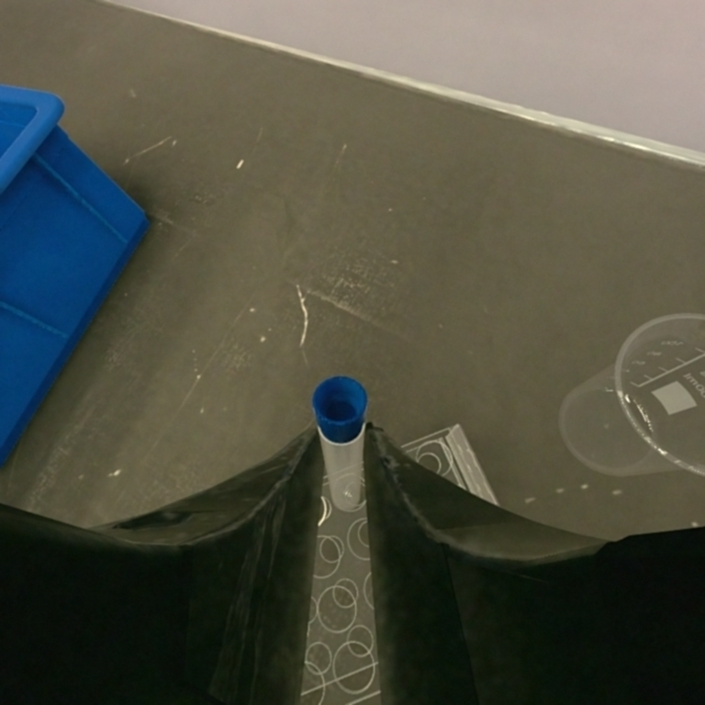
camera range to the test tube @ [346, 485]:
12.5 cm.
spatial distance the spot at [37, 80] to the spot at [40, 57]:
3.4 cm.
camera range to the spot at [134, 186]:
28.5 cm.
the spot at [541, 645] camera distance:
1.7 cm.
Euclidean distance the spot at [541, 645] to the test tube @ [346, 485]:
11.2 cm.
